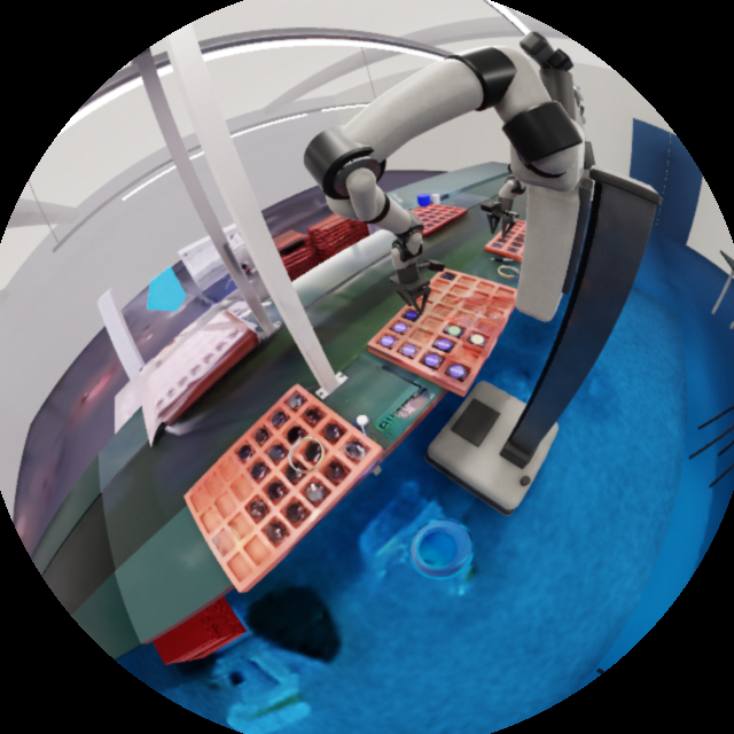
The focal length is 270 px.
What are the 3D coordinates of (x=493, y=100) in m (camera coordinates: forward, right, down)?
(0.173, 0.148, -0.312)

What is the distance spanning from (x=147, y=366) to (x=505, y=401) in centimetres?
174.5

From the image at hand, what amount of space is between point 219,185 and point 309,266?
6.520 feet

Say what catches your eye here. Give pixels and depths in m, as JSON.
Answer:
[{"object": "salmon-pink tray", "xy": [465, 296], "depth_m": 0.773}, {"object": "pale pink container", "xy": [182, 367], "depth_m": 0.804}, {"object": "post", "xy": [217, 158], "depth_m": 0.252}, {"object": "red tray", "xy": [223, 508], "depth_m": 0.500}, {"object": "blue waste bin", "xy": [447, 556], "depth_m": 0.906}]

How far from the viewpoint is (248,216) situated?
0.34m

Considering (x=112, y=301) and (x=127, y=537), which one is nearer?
(x=127, y=537)

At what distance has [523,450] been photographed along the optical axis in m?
0.87

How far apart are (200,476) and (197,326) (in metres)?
0.80

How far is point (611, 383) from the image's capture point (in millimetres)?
1180

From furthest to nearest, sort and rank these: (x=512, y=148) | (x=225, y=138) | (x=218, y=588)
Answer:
1. (x=218, y=588)
2. (x=512, y=148)
3. (x=225, y=138)

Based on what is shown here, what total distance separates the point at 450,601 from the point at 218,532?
0.97 m

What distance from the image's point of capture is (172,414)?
70.8 cm

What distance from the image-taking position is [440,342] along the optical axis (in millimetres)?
674

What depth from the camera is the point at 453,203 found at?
145.3cm

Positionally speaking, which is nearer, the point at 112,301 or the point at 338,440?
the point at 338,440

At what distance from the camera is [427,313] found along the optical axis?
2.476 ft

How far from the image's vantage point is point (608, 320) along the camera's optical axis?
0.37 meters

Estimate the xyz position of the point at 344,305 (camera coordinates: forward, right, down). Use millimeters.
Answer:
(921, -79, -216)
